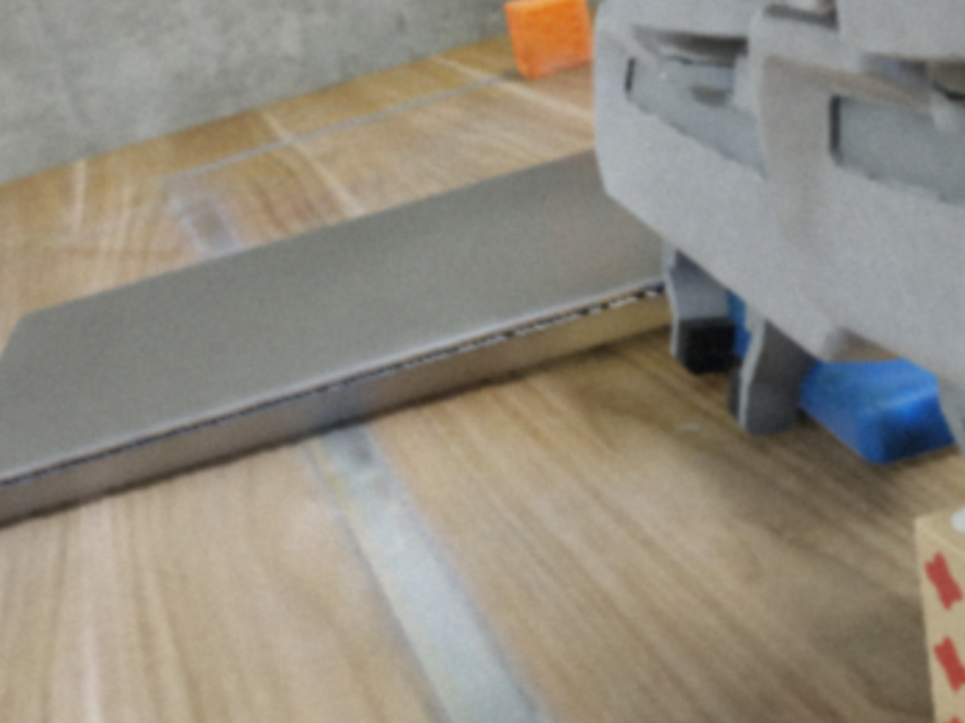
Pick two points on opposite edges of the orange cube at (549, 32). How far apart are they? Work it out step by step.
True span ~ 6.2 cm
Edges: (512, 41), (589, 24)
Span in pixels = sqrt((589 - 512)**2 + (41 - 24)**2) = 79 px
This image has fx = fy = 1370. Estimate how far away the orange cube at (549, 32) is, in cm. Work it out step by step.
Distance = focal length * true span / span in pixels = 1370 * 6.2 / 79 = 107.5 cm
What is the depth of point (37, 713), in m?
0.39
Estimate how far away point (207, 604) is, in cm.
42.3
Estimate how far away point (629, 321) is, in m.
0.53
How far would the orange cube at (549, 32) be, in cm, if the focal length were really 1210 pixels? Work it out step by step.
Distance = focal length * true span / span in pixels = 1210 * 6.2 / 79 = 95.0 cm
